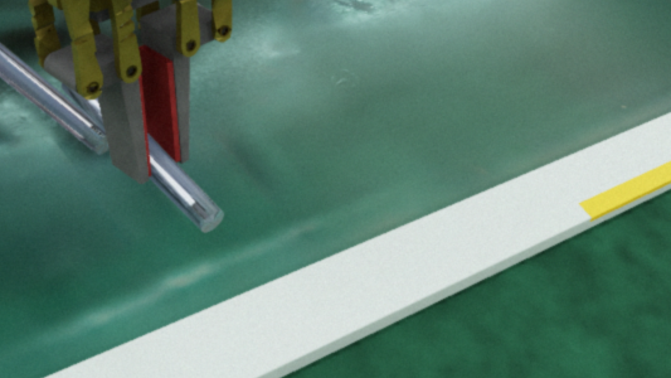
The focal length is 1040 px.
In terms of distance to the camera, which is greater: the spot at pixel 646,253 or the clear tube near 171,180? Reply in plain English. The spot at pixel 646,253 is deeper.
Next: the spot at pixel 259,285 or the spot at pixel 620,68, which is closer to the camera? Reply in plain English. The nearer one is the spot at pixel 259,285.
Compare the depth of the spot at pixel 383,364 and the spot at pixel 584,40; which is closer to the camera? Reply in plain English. Closer: the spot at pixel 383,364
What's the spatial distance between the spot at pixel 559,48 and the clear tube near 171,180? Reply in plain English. I get 0.344 meters.
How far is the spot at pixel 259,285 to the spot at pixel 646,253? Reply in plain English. About 0.237 meters, straight-line.
